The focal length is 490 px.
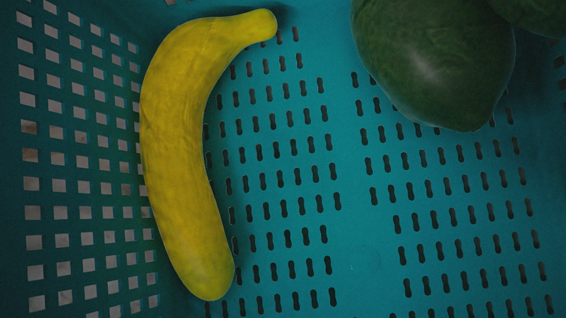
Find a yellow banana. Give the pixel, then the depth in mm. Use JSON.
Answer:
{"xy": [170, 78], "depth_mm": 232}

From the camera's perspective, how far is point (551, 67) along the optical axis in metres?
0.233

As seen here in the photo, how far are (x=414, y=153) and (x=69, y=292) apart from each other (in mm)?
193

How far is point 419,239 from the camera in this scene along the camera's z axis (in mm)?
239

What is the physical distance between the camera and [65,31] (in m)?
0.208

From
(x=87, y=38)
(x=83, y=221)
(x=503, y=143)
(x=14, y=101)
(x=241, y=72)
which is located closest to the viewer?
(x=14, y=101)

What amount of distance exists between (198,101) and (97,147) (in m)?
0.052

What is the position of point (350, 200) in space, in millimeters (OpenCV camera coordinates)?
(34, 21, 246)

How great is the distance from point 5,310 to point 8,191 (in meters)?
0.039

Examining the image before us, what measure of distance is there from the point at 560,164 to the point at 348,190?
0.100 metres

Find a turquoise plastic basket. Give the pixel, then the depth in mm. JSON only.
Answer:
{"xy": [538, 110], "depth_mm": 242}

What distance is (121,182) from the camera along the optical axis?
226mm

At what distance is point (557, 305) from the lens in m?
0.230

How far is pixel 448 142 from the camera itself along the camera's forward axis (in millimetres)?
245

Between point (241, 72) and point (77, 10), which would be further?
point (241, 72)

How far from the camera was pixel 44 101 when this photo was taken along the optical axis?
19.0 cm

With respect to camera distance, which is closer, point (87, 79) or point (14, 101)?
point (14, 101)

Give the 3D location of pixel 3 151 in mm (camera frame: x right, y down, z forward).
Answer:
(-95, -3, 169)

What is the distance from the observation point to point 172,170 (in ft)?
0.748
